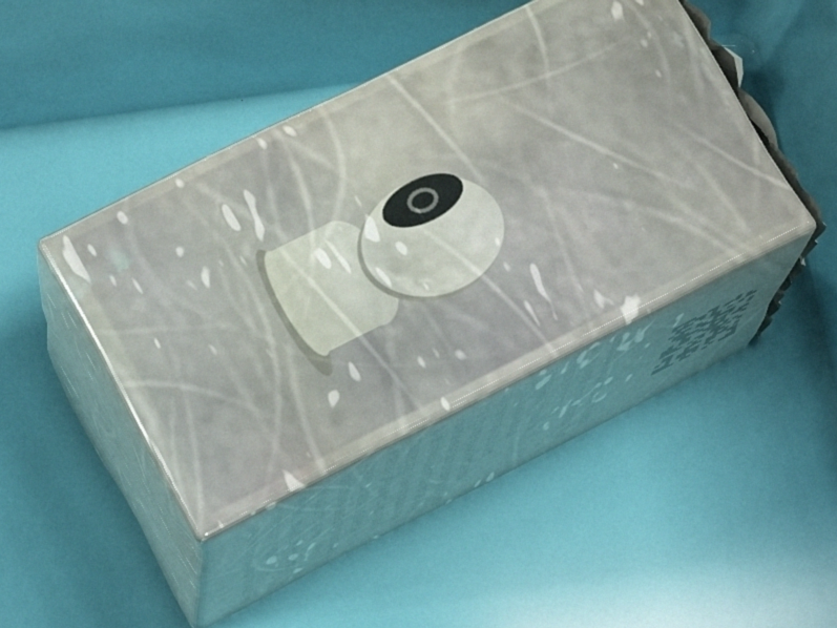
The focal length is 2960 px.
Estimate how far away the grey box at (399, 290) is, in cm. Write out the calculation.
Actual span: about 18.2 cm
Endpoints: (94, 448), (759, 105)
Span in pixels = sqrt((759 - 94)^2 + (448 - 105)^2) = 748 px
Depth = focal length * actual span / span in pixels = 2960 * 18.2 / 748 = 72.0 cm
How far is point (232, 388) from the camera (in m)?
0.685
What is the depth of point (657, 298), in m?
0.700
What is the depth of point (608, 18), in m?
0.721
